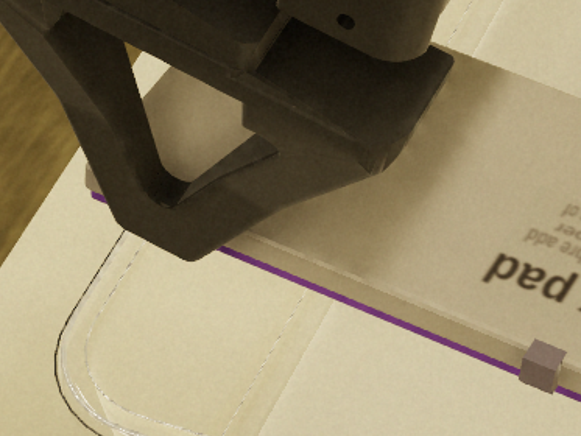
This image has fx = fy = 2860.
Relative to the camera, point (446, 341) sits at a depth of 430 millimeters.
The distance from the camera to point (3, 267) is 585 millimeters.
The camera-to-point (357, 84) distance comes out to 373 millimeters.
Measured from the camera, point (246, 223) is 419 millimeters away.
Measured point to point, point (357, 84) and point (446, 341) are 69 millimeters apart.
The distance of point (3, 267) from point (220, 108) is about 143 millimeters.
